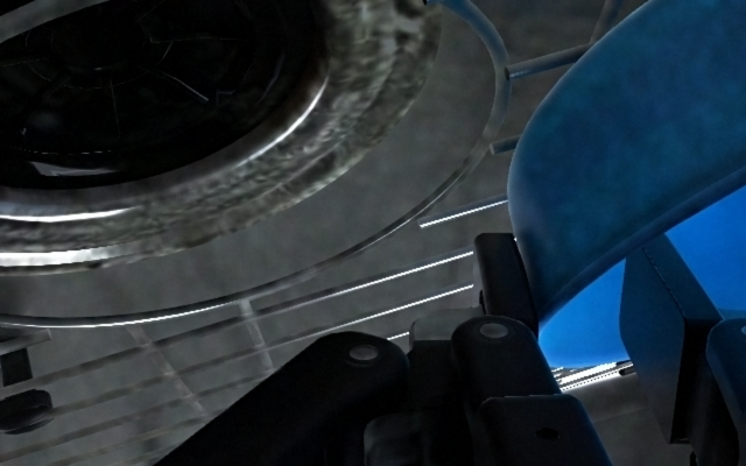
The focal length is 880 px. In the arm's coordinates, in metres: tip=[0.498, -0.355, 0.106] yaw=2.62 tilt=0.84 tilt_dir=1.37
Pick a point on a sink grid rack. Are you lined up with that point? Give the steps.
Sink grid rack: pixel (18, 396)
Spot straight below the gripper: (527, 192)
Gap right in the image ≈ -0.129 m
Gap up in the image ≈ -0.069 m
Image right, in the arm's axes = (cos(yaw), sin(yaw)) = (cos(2.62), sin(2.62)) = (-0.867, 0.498)
Image up, in the arm's axes = (-sin(yaw), cos(yaw)) = (-0.498, -0.867)
Move = gap right · image right + gap up · image up = -0.129 · (-0.867, 0.498) + (-0.069) · (-0.498, -0.867) = (0.146, -0.004) m
Goal = tip + move = (0.498, -0.355) + (0.146, -0.004) = (0.644, -0.359) m
Length of the move = √(0.146² + (-0.004)²) = 0.146 m
Lined up (within 0.02 m)? 0.146 ≥ 0.02, so no
